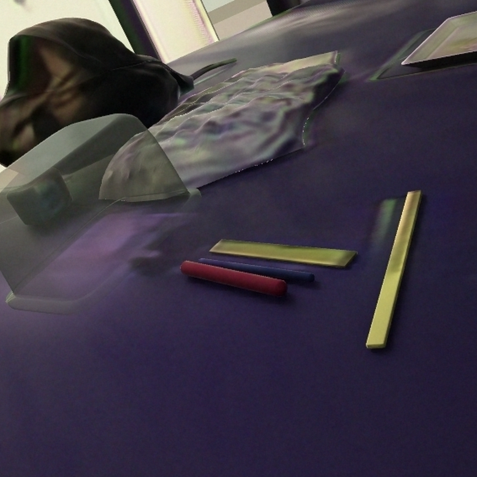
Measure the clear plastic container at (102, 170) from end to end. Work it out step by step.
True size ≈ 22.2 cm
Edges: (3, 275), (159, 144)
Size in the image = √((159 − 3)² + (275 − 144)²) = 204 px
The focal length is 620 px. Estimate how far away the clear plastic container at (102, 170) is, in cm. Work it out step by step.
Distance from the camera = focal length × true size / size in the image = 620 × 22.2 / 204 = 67.5 cm
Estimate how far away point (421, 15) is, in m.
1.004
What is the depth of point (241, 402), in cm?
41.6
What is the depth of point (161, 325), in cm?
54.1
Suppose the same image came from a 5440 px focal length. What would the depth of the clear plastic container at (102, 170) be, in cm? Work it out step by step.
Distance from the camera = focal length × true size / size in the image = 5440 × 22.2 / 204 = 592.0 cm
